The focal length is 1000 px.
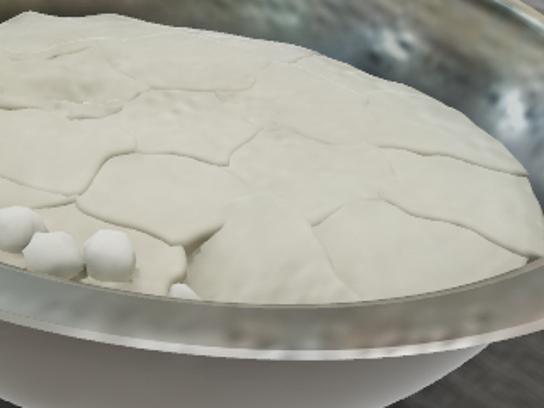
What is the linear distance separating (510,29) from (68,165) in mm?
80

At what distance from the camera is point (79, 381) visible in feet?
0.346

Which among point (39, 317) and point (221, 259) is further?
point (221, 259)

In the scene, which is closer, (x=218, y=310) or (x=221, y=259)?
(x=218, y=310)

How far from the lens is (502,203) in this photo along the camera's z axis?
0.477ft

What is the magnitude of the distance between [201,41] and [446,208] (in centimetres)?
5.9

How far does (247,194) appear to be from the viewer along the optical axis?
0.134 m

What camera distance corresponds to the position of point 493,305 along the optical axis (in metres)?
0.100

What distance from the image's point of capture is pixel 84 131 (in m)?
0.141

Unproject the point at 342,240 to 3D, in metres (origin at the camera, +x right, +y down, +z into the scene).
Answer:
(0.009, 0.005, 0.129)

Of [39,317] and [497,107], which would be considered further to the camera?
[497,107]

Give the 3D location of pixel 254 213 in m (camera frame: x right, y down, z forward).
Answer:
(-0.002, 0.001, 0.128)

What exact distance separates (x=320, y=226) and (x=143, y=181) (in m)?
0.024

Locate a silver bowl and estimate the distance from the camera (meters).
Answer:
(123,352), 0.101 meters

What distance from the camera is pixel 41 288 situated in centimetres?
9.2

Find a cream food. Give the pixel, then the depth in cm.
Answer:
[216,136], 14.6 cm

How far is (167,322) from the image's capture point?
0.090 metres

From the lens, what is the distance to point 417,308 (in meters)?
0.098
